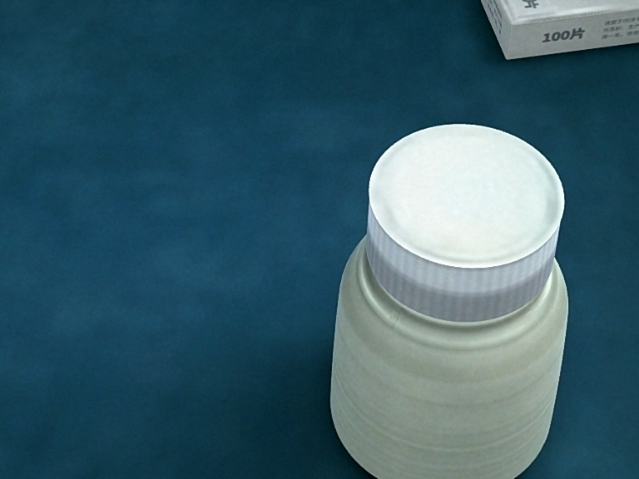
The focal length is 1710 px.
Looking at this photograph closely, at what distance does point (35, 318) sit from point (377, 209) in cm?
15.1

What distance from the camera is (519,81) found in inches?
24.70

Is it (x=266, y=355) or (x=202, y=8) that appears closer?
(x=266, y=355)

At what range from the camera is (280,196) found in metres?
0.59

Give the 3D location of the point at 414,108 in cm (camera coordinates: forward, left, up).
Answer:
(61.7, -3.4, 4.7)

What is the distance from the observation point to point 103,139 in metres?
0.60

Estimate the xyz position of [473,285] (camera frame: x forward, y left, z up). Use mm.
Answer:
(442, -40, -12)

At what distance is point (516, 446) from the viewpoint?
49.4 cm

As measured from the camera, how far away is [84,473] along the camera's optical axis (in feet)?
1.68

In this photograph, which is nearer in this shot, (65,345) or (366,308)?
(366,308)

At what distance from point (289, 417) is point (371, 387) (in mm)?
55

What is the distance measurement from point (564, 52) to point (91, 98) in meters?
0.18

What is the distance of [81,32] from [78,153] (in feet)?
0.21

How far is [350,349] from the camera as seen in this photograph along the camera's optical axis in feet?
1.57

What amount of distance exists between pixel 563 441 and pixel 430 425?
0.06m

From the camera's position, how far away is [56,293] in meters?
0.56

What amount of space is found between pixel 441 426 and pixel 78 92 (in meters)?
0.21

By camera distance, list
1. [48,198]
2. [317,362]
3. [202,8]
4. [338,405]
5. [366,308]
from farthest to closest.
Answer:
[202,8] → [48,198] → [317,362] → [338,405] → [366,308]

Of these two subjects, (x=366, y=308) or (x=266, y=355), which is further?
(x=266, y=355)

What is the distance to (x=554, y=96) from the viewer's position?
0.62 meters

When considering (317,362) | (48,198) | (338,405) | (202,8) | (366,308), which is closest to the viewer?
(366,308)

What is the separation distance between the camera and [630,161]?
601 mm

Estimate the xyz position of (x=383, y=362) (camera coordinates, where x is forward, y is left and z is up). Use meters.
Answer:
(0.468, -0.017, -0.034)
